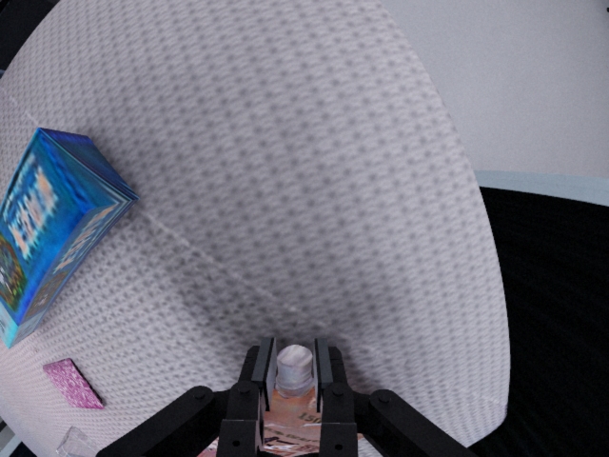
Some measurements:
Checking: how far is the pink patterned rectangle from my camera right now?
approximately 0.163 metres
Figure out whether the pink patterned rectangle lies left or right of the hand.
left
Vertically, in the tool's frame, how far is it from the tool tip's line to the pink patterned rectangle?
down: 0.092 metres
